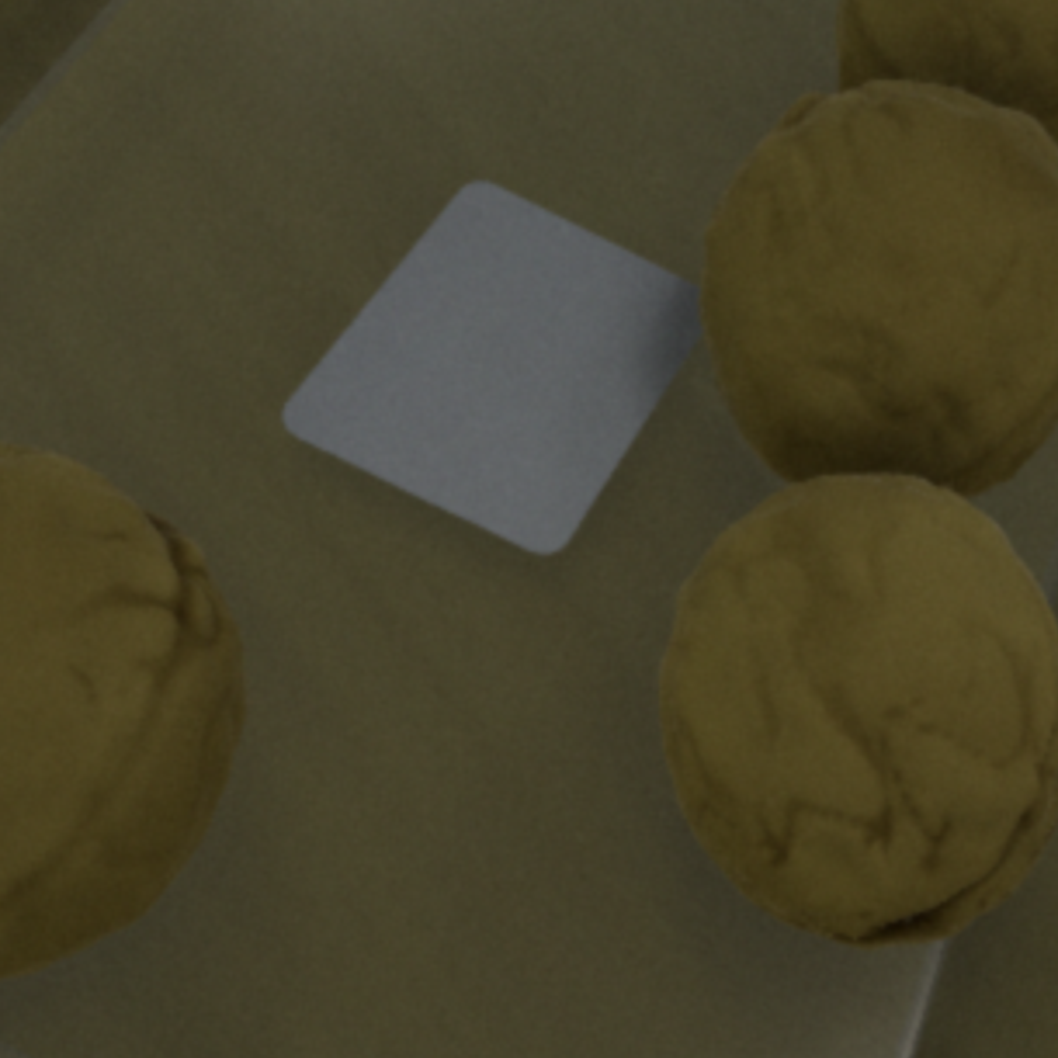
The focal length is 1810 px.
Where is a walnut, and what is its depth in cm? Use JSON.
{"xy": [834, 660], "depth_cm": 13.8}
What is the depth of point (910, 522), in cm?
14.5
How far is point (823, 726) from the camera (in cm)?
13.8
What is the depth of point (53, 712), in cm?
11.9
